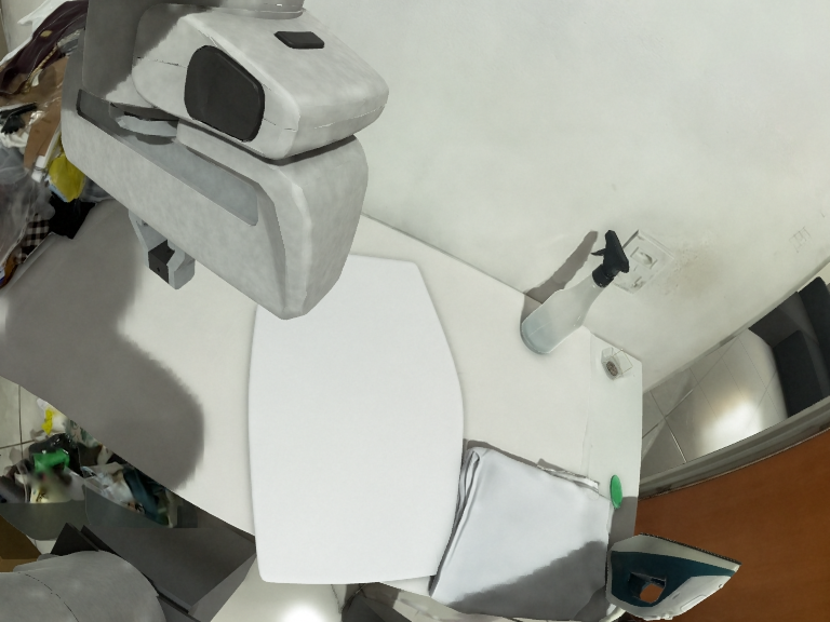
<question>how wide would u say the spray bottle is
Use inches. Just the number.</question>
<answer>2.9</answer>
